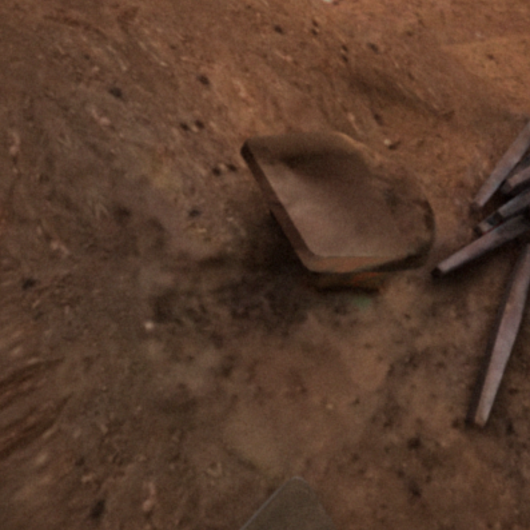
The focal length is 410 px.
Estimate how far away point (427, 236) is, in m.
0.344
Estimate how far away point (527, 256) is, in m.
0.442
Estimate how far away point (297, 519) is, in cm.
20.1
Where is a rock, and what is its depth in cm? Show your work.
Location: (329, 192)
Edges: (311, 132), (385, 280)
Size in the image = √((385 − 311)² + (280 − 132)²) = 165 px
Actual size ≈ 15.1 cm
Depth = focal length × actual size / size in the image = 410 × 15.1 / 165 = 37.5 cm
